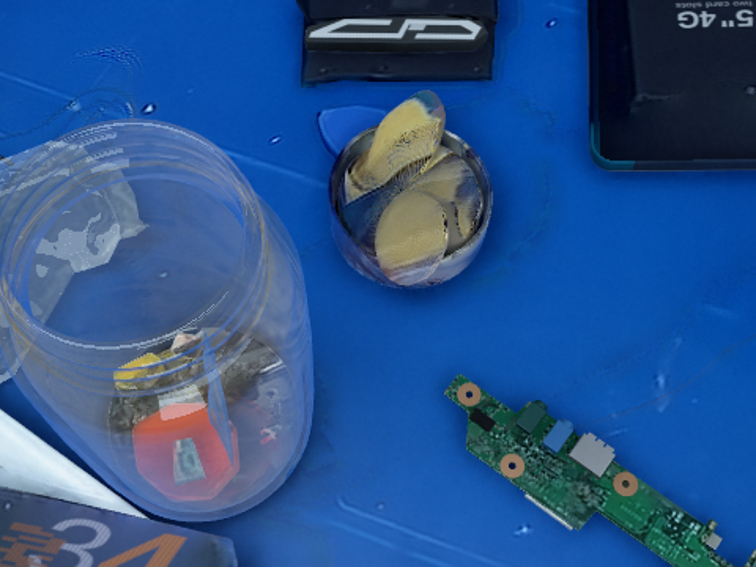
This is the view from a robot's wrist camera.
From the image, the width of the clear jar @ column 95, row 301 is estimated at 8 cm.
